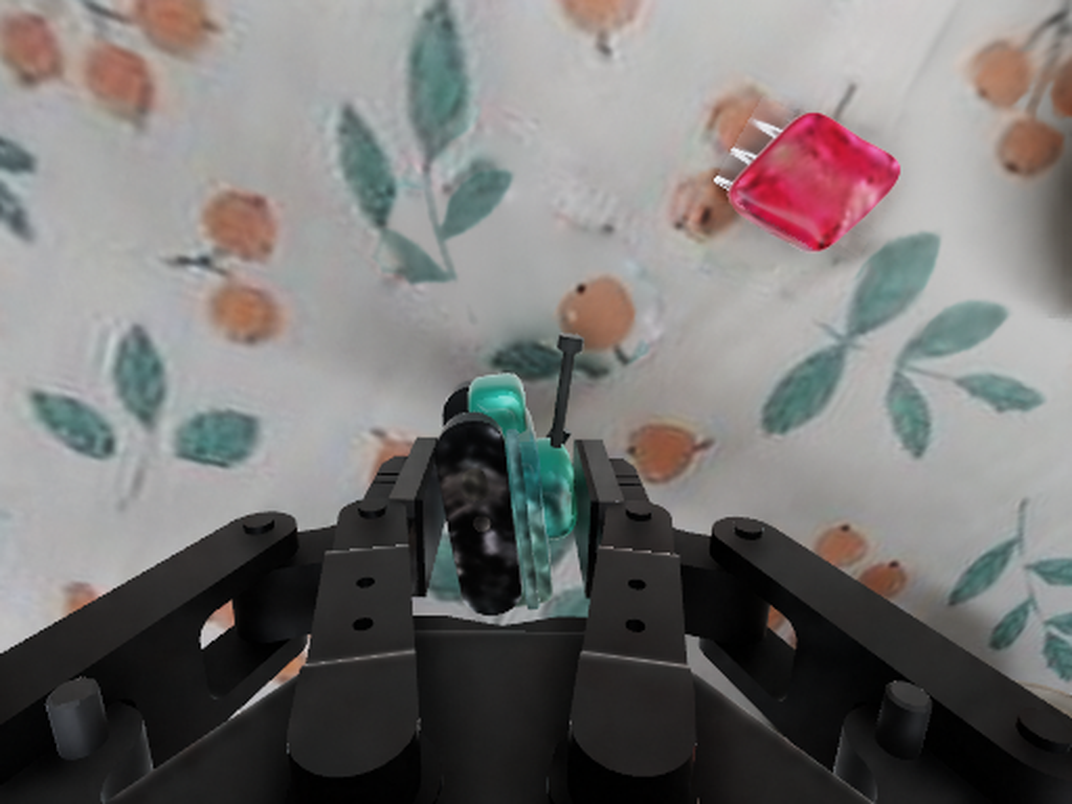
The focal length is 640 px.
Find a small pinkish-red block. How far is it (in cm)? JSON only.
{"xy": [838, 202], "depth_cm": 19.5}
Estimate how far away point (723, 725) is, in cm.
7.2
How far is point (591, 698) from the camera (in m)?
0.06
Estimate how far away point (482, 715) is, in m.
0.07
